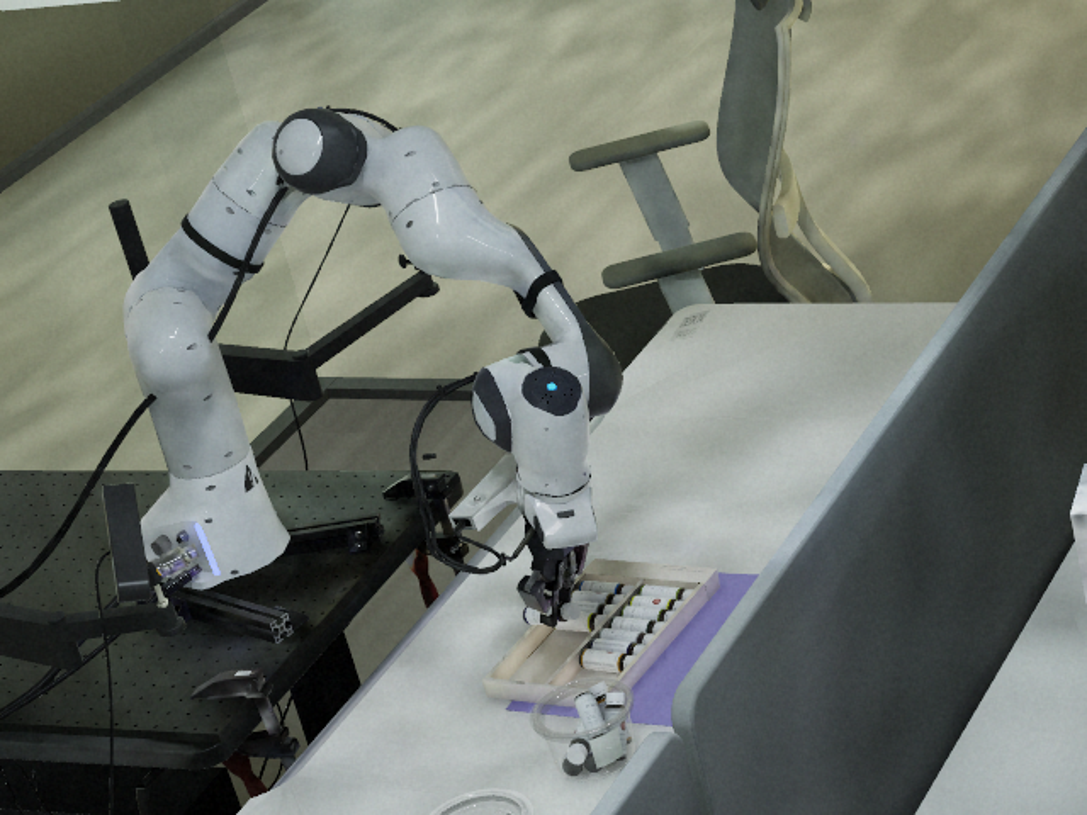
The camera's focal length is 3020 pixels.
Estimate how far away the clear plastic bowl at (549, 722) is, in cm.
352.9
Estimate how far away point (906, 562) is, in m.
3.25
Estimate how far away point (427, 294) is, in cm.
421.4
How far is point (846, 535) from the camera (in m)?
3.11
